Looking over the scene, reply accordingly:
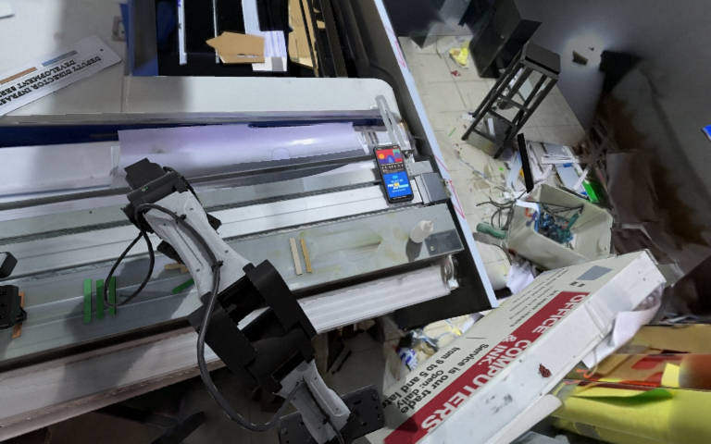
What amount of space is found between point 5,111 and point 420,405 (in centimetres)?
154.6

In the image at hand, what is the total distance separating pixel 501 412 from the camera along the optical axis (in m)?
1.108

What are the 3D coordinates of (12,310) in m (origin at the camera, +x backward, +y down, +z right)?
(-0.513, 0.142, -0.551)

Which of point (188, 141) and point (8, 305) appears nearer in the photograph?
point (8, 305)

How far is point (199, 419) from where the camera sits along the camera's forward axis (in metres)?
1.308

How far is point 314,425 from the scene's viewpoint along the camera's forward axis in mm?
446

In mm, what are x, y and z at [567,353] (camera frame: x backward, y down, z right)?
(-1230, 508, 819)

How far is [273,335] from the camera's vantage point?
1.134ft

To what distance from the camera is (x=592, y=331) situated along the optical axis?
4.212 ft

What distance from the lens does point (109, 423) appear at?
3.912ft

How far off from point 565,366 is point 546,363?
0.255 feet

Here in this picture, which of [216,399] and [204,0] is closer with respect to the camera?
[216,399]

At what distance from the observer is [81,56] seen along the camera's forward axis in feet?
2.839

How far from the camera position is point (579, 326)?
1281 mm

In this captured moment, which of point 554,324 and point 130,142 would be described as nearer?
point 130,142

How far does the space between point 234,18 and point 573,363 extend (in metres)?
2.002

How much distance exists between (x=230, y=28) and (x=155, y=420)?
165.6cm
